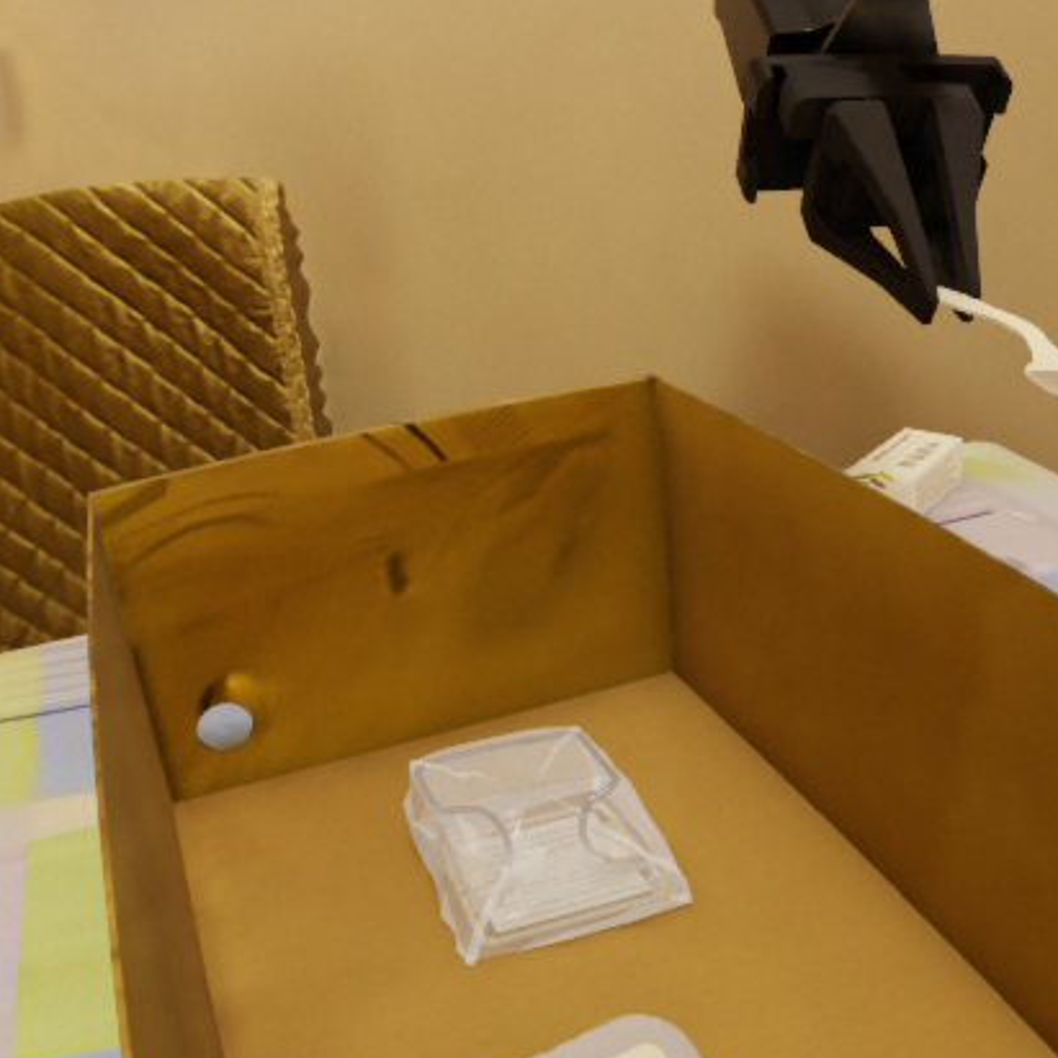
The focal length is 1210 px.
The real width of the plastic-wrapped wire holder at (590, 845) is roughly 2.8 inches.
